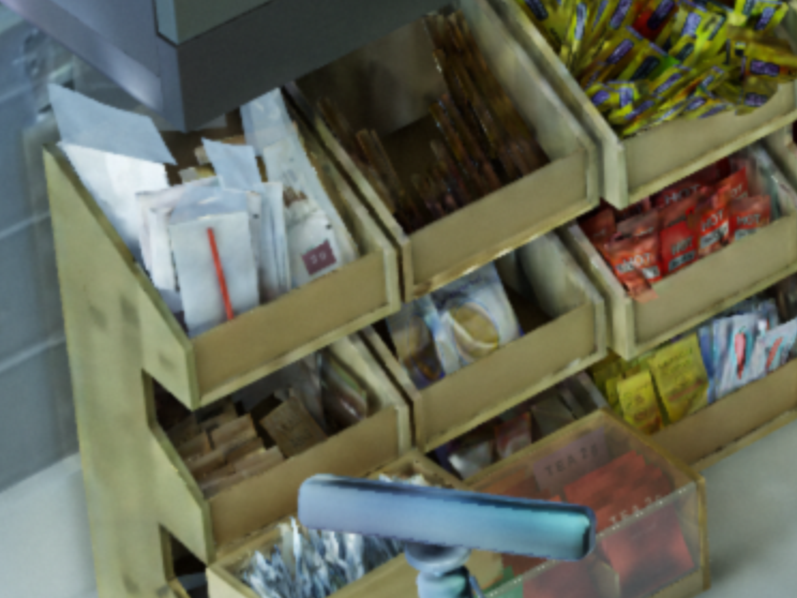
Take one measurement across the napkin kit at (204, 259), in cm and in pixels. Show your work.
True span ≈ 5.0 cm
Edges: (175, 263), (252, 253)
Span in pixels = √((252 - 175)² + (263 - 253)²) = 78 px
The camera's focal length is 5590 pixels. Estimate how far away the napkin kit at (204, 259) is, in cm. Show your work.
Distance = focal length × true span / span in pixels = 5590 × 5.0 / 78 = 358.3 cm
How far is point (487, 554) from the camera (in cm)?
365.9
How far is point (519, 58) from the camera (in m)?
3.746
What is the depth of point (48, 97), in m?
3.638
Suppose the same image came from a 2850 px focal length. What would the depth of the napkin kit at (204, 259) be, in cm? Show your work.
Distance = focal length × true span / span in pixels = 2850 × 5.0 / 78 = 182.7 cm
